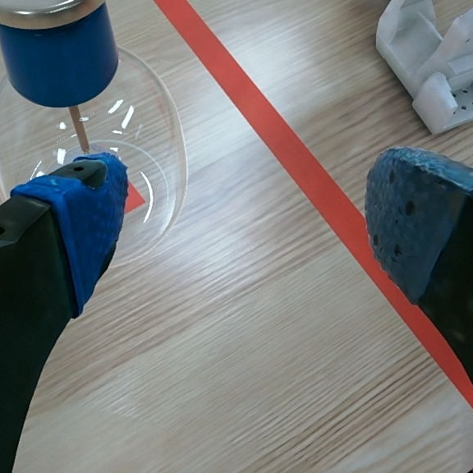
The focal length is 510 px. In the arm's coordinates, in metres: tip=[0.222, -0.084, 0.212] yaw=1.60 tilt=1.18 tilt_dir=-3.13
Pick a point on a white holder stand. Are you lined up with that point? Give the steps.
White holder stand: pixel (466, 83)
Spot straight below the gripper: (207, 322)
Error right in the image: about 0.158 m
Error up in the image: about 0.150 m
Image right, in the arm's axes = (cos(yaw), sin(yaw)) = (cos(1.60), sin(1.60)) = (-0.029, 1.000)
Image up, in the arm's axes = (-sin(yaw), cos(yaw)) = (-1.000, -0.029)
Move = error right * image right + error up * image up = 0.158 * (-0.029, 1.000) + 0.150 * (-1.000, -0.029) = (-0.155, 0.154) m
Target = tip + move = (0.222, -0.084) + (-0.155, 0.154) = (0.067, 0.070) m
Length of the move = sqrt((-0.155)^2 + 0.154^2) = 0.218 m
Lined up (within 0.02 m)? 0.218 >= 0.02, so no
